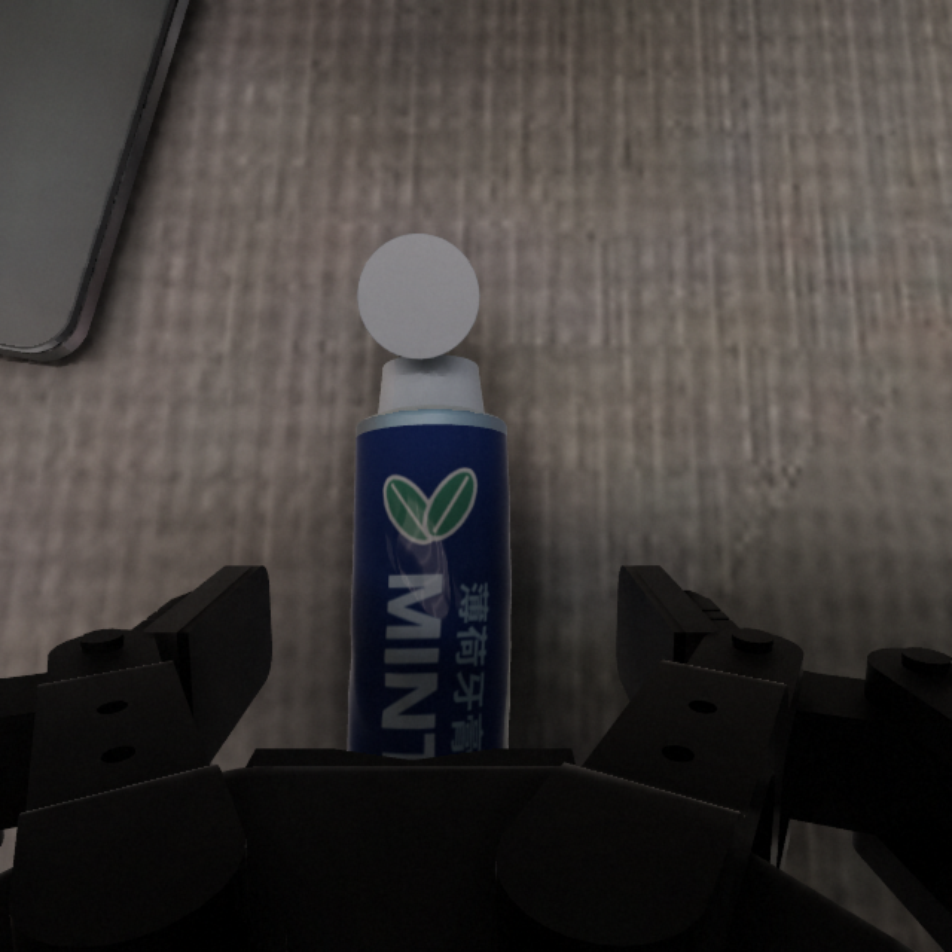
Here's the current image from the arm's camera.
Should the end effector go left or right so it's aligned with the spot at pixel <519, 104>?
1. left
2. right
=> 2. right
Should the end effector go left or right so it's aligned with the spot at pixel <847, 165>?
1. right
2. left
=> 1. right
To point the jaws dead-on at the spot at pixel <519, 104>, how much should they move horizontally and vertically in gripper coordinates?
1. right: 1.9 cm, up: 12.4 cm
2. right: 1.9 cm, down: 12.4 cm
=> 1. right: 1.9 cm, up: 12.4 cm
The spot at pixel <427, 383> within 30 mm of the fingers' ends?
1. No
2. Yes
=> 1. No
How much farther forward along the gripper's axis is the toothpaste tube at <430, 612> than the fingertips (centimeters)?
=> 1.5 cm
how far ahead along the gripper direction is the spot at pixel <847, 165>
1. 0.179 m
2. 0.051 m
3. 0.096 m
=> 3. 0.096 m
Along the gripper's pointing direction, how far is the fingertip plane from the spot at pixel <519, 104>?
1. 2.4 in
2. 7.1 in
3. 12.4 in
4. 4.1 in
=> 4. 4.1 in
